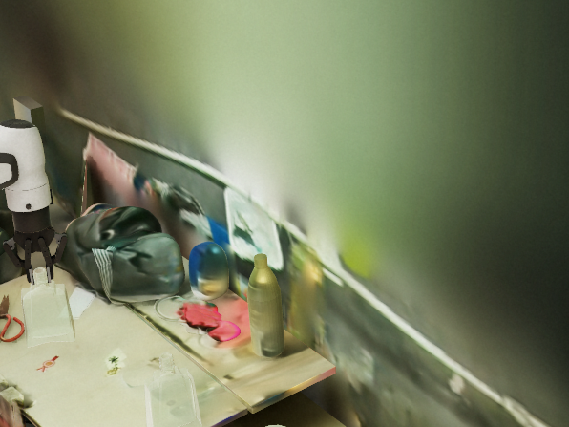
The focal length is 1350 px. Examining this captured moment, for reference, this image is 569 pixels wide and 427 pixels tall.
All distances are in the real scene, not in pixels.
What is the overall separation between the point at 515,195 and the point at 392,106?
12.83 inches

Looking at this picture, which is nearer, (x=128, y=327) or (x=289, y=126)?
(x=289, y=126)

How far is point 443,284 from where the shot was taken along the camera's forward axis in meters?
2.498

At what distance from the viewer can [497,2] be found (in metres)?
2.159

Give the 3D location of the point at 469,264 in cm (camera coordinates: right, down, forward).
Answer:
(33.1, 9.1, 241.7)

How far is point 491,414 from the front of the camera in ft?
8.177

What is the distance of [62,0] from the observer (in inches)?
138.07

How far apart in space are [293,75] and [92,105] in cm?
98.4

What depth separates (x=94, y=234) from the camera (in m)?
3.173

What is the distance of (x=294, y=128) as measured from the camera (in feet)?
9.071

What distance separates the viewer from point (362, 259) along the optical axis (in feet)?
8.852

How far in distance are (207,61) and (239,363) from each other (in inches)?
26.21

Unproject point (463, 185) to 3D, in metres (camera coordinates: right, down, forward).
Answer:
(0.314, -0.049, 2.366)

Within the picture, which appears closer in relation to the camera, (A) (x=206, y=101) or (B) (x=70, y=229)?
(A) (x=206, y=101)

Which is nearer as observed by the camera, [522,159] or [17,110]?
[522,159]

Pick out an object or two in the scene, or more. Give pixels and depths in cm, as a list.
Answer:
- grey bag [140,249]: 310.9 cm
- red cloth [196,309]: 307.5 cm
- olive bottle [269,308]: 284.7 cm
- blue rounded container [208,286]: 311.0 cm

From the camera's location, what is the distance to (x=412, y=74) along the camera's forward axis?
7.851ft

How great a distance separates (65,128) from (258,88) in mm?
1053
